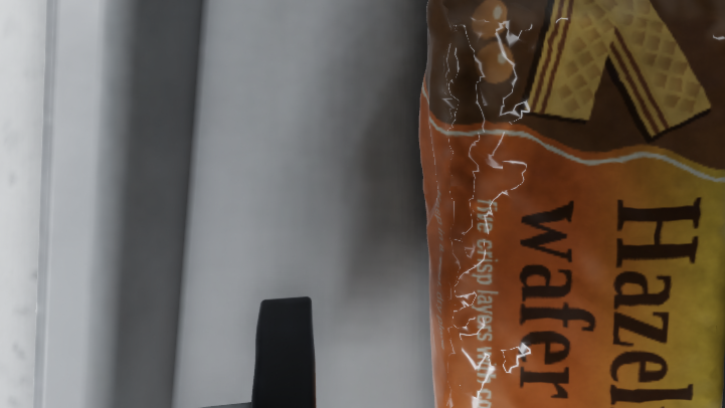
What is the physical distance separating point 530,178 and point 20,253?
0.273ft

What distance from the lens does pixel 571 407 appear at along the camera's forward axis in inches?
6.57

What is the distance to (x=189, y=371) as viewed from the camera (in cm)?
19.1

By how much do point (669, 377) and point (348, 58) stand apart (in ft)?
0.213

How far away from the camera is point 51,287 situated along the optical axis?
167 mm

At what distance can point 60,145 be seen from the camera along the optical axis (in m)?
0.160

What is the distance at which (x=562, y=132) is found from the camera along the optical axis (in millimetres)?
154

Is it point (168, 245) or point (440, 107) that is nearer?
point (440, 107)

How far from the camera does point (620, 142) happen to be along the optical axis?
0.506 feet

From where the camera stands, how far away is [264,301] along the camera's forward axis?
159 mm

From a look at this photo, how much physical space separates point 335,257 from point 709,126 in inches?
2.42

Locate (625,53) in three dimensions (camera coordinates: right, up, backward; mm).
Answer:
(34, 19, -151)

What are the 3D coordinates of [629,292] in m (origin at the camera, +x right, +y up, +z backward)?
(0.036, -0.012, -0.161)

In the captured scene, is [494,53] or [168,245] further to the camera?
[168,245]

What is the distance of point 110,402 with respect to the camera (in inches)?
6.90

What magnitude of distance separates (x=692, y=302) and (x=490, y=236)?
0.029m
